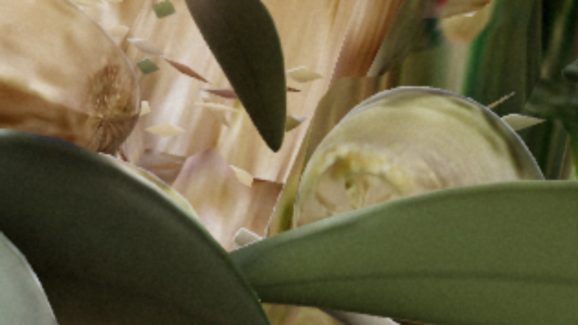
What's the distance to the surface at (x=452, y=4) from the camera position? Reply in plain English.
Roughly 55.6 centimeters.
Can you tell how far the seedling near (x=101, y=243) is from the camera? Reply in plain English.
It's 36.9 centimeters away.
What's the z-distance of the surface at (x=331, y=2) from the camera? Reply in plain English.
Around 59.4 centimeters.
Which is more close to camera, the surface at (x=441, y=122) or the surface at (x=191, y=136)? Reply in plain English.
That would be the surface at (x=441, y=122).
